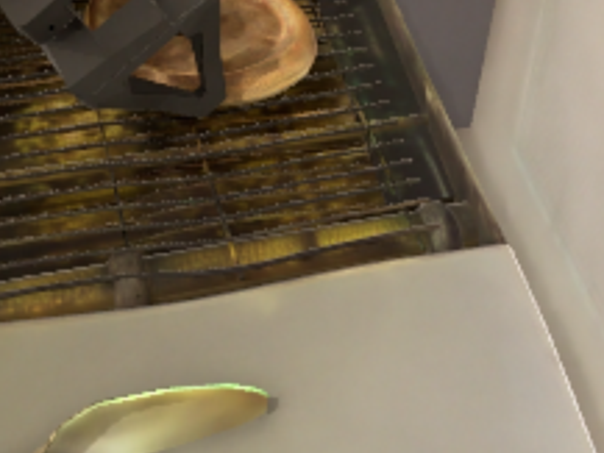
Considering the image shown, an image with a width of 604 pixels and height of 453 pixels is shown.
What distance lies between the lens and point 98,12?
1.796ft

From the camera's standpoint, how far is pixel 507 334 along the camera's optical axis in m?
0.447

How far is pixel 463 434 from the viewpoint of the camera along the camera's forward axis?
423mm

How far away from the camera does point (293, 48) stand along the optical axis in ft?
1.766

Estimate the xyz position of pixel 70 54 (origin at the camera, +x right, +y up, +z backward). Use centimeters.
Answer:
(-8.6, 6.5, -43.3)

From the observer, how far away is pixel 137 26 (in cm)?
43.4

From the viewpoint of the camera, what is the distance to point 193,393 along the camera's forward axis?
39.3cm

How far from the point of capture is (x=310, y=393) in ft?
1.406

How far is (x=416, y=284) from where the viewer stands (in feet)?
1.501

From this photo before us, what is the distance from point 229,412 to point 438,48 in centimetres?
38.9

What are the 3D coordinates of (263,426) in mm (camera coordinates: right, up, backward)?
(-14, -73, -420)

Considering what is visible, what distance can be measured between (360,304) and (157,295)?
85 millimetres

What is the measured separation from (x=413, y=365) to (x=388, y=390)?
0.58 inches

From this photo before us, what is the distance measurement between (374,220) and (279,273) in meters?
0.048

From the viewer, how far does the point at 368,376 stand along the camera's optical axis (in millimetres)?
434

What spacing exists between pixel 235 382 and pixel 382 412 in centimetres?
5.6

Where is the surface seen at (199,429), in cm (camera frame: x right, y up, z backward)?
(-3.7, -7.2, -41.3)

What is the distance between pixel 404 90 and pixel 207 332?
17.9cm
